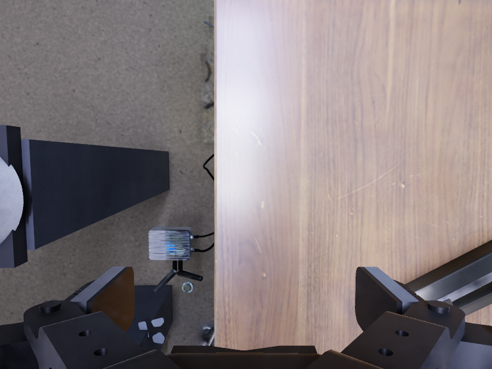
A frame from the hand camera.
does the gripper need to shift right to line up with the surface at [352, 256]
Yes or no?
Yes

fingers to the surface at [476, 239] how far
Approx. 43.7 centimeters

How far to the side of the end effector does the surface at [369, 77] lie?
Right by 15.4 centimeters

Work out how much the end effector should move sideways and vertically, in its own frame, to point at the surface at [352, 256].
Right by 13.7 centimeters / down by 7.4 centimeters

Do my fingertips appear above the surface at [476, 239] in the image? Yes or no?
No

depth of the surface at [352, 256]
Approx. 46.2 centimeters

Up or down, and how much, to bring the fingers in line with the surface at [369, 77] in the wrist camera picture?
Up by 15.3 centimeters

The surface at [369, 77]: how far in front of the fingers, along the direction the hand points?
Approx. 31.2 centimeters

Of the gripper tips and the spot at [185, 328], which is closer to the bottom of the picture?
The spot at [185, 328]

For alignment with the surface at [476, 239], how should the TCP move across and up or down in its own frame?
Right by 29.8 centimeters / down by 5.2 centimeters

